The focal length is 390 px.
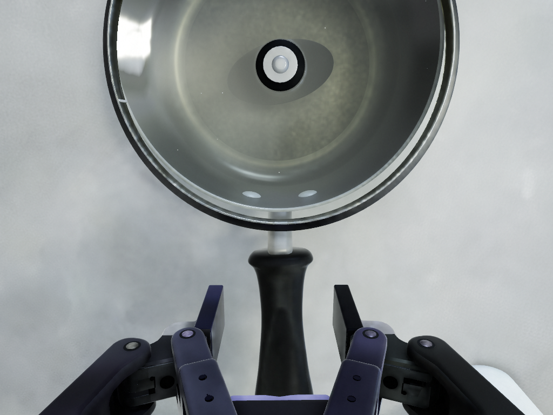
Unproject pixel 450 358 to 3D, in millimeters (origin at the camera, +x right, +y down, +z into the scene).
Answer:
(57, 49, 127)

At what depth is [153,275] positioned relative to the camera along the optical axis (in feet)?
0.993

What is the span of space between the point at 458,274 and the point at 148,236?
241 millimetres

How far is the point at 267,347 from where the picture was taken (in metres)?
0.206

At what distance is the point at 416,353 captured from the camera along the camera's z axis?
0.429 feet

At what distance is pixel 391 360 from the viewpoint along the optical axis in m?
0.135

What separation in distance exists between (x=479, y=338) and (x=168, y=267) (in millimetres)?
256

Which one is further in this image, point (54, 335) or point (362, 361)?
point (54, 335)

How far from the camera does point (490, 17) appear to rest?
0.854ft

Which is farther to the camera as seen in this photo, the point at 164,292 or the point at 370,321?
the point at 164,292

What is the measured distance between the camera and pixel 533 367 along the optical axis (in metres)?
0.322

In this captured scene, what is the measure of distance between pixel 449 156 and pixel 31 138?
301 mm

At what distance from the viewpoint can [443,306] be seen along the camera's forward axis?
12.17 inches

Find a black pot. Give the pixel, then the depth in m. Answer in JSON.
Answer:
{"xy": [287, 343], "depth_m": 0.205}

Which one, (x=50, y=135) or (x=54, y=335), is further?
(x=54, y=335)

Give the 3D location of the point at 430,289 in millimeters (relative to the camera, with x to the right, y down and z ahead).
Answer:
(121, 65, 306)

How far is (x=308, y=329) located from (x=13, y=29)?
30.2 centimetres

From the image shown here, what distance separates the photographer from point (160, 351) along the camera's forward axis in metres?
0.139
